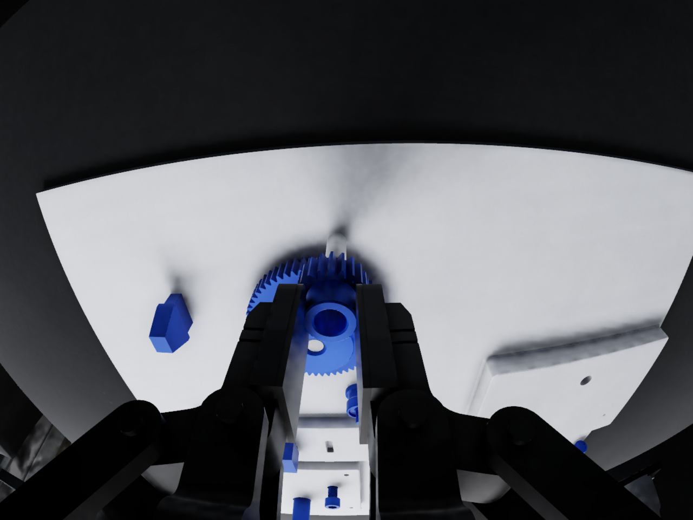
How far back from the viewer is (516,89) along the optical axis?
106mm

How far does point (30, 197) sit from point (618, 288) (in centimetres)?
33.3

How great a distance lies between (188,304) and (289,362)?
0.105 m

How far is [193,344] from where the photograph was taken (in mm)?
164

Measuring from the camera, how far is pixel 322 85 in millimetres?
108

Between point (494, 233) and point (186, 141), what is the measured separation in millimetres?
131

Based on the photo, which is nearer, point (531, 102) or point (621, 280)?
point (531, 102)

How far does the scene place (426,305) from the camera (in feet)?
0.489

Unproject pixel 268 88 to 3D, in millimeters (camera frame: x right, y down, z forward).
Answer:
(-28, -62, 108)

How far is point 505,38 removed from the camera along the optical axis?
0.317 feet

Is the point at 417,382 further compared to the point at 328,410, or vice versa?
the point at 328,410

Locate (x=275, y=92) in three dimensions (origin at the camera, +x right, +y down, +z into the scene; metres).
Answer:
(-0.026, -0.060, 0.109)

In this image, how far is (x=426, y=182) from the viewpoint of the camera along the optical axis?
4.74 inches

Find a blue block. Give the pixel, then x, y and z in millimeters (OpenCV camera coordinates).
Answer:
[166, 331], at (-77, 31, 127)

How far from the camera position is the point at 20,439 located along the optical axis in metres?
0.582

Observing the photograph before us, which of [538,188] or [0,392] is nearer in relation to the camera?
[538,188]

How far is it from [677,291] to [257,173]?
26.6 cm

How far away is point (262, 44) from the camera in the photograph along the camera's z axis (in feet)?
0.328
